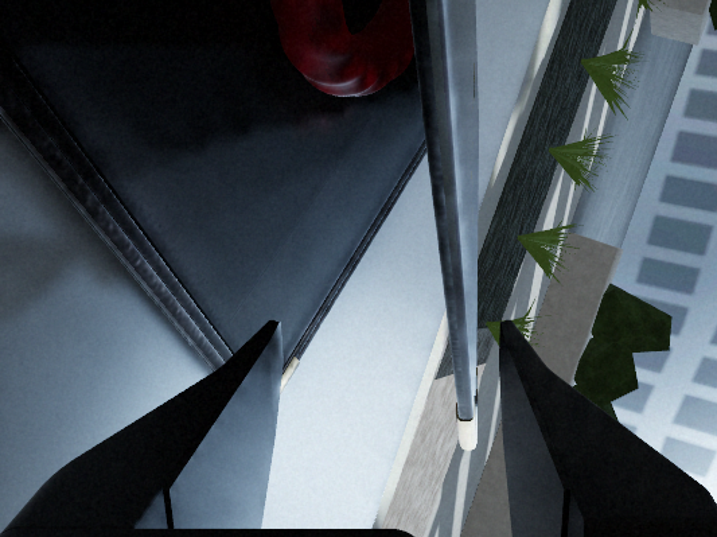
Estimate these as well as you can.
In the end effector's frame, where vertically is the spot at [370, 66] compared with the gripper's line of pointing, in centimetres? Roughly is fine. Return JSON. Positive means down.
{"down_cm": -6}
fingertips to the spot at [339, 150] under 6cm? Return JSON.
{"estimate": false}
How far to the left or right of where the gripper is pointing is the spot at [193, 251], in centimetres? Roughly is fine. Return JSON. Count right as positive.
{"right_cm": -5}
Do the fingers need to come up or go down in the wrist cam's view to aim at the spot at [193, 251]? Return JSON.
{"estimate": "up"}
What's the forward offset of the spot at [370, 66] from the fingertips along the tool axis, in centimetres? Roughly is fine. Return JSON.
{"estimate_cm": 4}
